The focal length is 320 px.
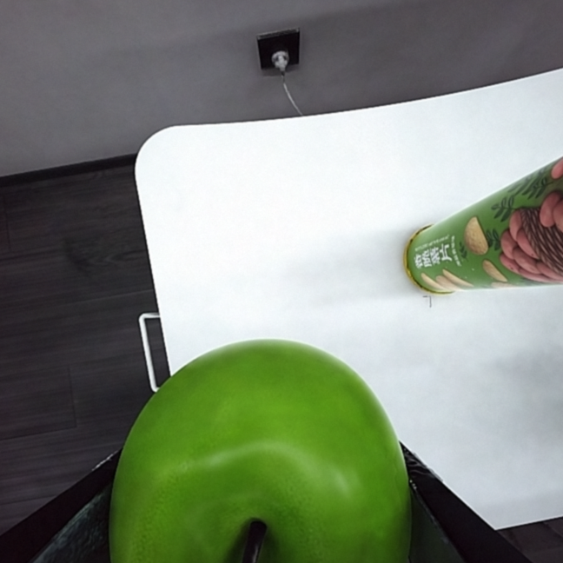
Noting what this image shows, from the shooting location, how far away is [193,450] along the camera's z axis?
2.52 inches

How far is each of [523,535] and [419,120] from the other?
669 millimetres

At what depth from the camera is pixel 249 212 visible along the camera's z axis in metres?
0.329

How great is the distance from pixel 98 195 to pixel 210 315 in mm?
924

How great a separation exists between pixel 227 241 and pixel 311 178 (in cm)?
11.0

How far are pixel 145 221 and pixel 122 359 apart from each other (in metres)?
0.806

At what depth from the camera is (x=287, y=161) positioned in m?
0.330

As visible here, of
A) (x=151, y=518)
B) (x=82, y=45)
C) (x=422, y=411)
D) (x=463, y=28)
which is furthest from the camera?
(x=463, y=28)

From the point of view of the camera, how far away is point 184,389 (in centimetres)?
7.5

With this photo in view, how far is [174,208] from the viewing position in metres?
0.332

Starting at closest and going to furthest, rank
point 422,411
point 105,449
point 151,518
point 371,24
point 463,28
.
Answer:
point 151,518
point 422,411
point 371,24
point 463,28
point 105,449

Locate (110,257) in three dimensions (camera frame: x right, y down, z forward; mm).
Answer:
(-540, -75, 1012)

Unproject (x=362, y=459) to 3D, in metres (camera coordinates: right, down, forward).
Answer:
(0.017, 0.037, 0.066)

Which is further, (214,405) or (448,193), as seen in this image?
(448,193)

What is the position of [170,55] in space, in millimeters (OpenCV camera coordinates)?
(-220, -450, 635)

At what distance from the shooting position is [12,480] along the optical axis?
0.982 metres

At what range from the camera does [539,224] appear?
0.475 ft

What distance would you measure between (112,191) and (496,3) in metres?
1.089

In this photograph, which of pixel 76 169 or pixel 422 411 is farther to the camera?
pixel 76 169

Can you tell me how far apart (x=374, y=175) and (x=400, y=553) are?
0.318m

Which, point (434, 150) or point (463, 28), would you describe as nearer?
point (434, 150)

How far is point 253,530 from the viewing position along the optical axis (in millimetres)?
67

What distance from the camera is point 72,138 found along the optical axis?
85.0 cm
